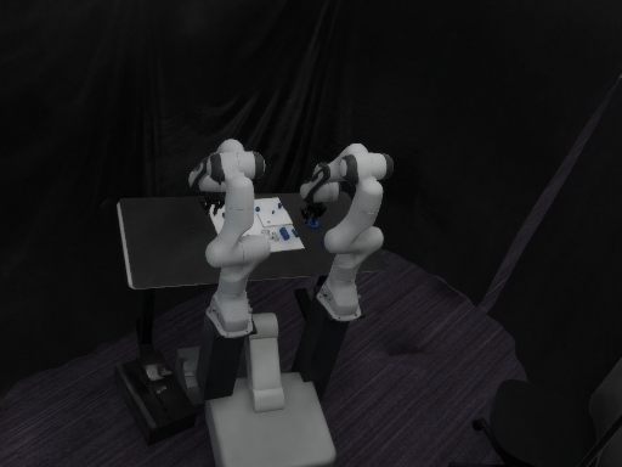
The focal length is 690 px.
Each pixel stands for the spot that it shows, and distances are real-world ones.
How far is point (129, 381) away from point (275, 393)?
27.27 inches

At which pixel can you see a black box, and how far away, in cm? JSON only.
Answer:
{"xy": [160, 415], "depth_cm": 315.2}

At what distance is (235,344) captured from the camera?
2.93m

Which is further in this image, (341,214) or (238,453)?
(341,214)

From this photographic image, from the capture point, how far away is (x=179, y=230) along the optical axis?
3.19m

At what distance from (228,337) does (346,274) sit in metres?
0.56

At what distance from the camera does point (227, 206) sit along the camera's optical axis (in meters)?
2.54

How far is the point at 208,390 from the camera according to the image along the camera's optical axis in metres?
3.09

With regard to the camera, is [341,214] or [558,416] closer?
[558,416]

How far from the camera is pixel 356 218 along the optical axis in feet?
8.90

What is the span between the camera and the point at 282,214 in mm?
3401

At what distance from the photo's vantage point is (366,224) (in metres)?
2.73

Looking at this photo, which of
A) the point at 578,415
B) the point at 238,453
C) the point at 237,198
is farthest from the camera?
the point at 578,415

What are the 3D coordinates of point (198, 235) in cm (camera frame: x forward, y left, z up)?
(319.2, 52.3, -0.8)

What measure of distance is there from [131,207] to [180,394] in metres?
0.92

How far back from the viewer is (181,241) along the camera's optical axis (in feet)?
10.29

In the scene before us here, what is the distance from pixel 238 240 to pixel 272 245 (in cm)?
66.5

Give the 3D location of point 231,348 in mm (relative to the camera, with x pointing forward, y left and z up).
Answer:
(2940, 341, -492)
